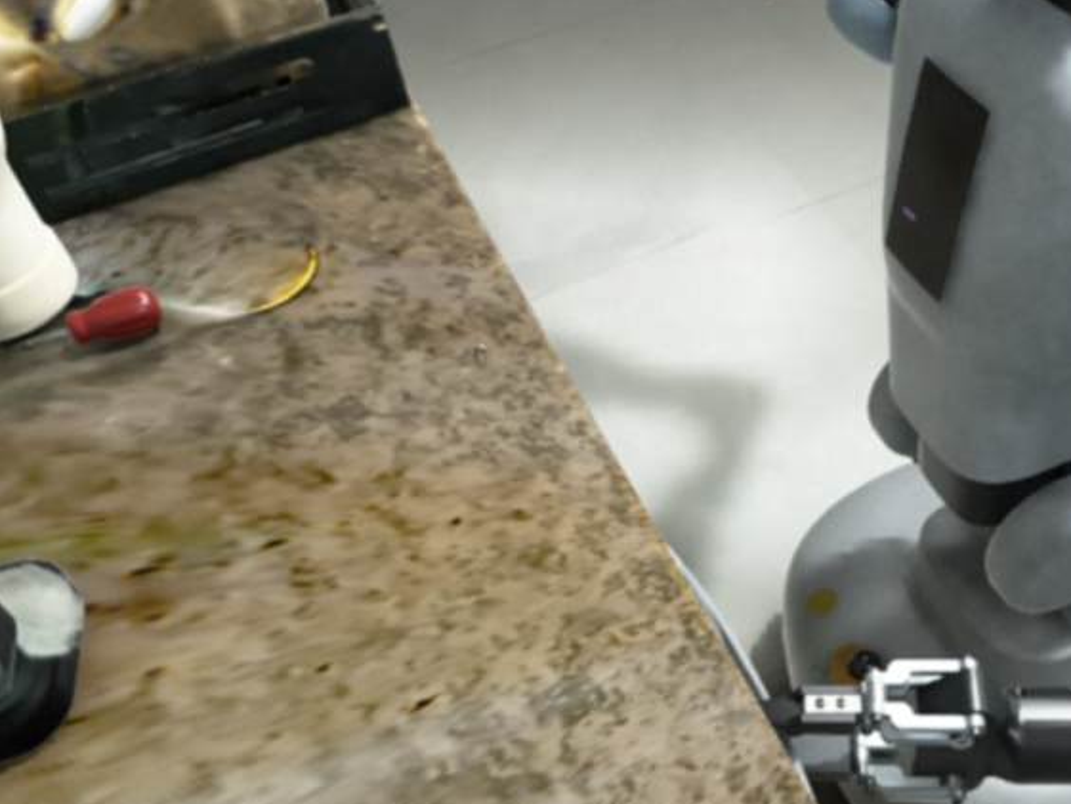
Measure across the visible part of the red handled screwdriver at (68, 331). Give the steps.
Real size: about 9.3 cm
Opposite edges: (5, 353), (158, 302)
Apparent size = sqrt((158 - 5)^2 + (353 - 302)^2) = 161 px
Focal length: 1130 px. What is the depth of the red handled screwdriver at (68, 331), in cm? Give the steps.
Depth = focal length * real size / apparent size = 1130 * 9.3 / 161 = 65.3 cm
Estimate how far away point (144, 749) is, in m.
0.524
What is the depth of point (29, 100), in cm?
74.7
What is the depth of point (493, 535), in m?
0.586
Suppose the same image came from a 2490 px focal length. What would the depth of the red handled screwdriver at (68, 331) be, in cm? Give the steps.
Depth = focal length * real size / apparent size = 2490 * 9.3 / 161 = 143.8 cm
